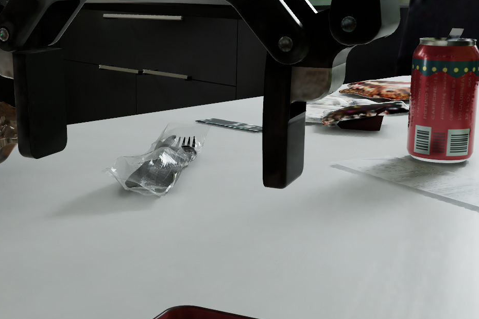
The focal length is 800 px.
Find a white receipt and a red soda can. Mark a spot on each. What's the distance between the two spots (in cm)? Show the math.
White receipt: pixel (398, 170), depth ≈ 76.8 cm
Red soda can: pixel (442, 80), depth ≈ 78.3 cm
Offset across the image ≈ 9.9 cm
Depth offset = 78.3 − 76.8 = 1.5 cm
Distance = √(offset across the image² + depth offset²) = √(9.9² + 1.5²) = 10.0 cm
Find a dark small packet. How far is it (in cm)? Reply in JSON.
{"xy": [362, 113], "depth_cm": 97.7}
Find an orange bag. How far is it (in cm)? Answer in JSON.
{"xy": [370, 90], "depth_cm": 126.3}
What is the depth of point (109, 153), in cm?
84.9
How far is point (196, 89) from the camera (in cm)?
215.6
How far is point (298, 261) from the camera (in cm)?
51.9
